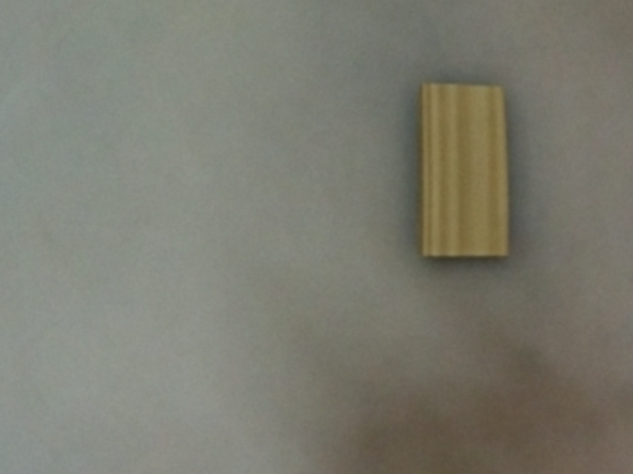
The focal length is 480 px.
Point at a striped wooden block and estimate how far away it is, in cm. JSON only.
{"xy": [449, 111], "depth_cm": 16.0}
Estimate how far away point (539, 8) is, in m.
0.181
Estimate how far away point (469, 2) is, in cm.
18.2
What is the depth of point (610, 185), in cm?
17.1
